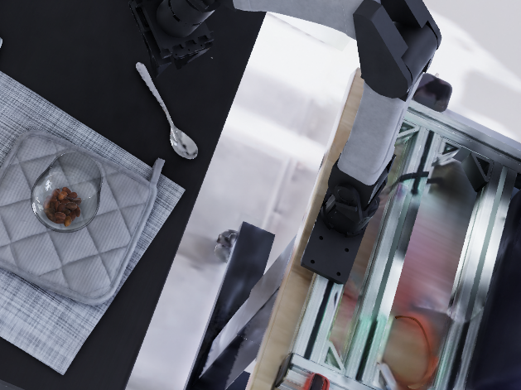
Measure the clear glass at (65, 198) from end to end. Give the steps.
Actual size ≈ 11.0 cm
Edge pixels: (43, 224), (97, 162)
Apparent size = √((97 - 43)² + (224 - 162)²) = 82 px
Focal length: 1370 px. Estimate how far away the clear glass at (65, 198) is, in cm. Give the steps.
Distance from the camera = focal length × actual size / apparent size = 1370 × 11.0 / 82 = 183.8 cm
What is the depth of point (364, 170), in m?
1.781
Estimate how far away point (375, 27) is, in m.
1.552
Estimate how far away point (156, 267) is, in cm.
186.0
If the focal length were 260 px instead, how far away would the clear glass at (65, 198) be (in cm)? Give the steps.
Distance from the camera = focal length × actual size / apparent size = 260 × 11.0 / 82 = 34.9 cm
